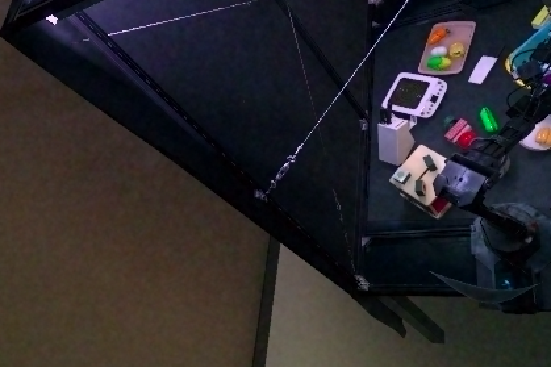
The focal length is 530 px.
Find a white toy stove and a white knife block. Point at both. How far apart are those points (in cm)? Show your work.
White toy stove: pixel (424, 103), depth ≈ 177.2 cm
White knife block: pixel (395, 142), depth ≈ 168.9 cm
Gap across the image ≈ 18.2 cm
Depth gap = 177.2 − 168.9 = 8.3 cm
Distance = √(gap across the image² + depth gap²) = √(18.2² + 8.3²) = 20.0 cm
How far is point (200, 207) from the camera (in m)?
2.29
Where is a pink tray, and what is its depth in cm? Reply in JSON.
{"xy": [458, 30], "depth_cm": 187.3}
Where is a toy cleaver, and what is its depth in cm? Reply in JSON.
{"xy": [479, 74], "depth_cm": 173.9}
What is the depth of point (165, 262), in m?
2.06
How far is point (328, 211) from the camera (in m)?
1.54
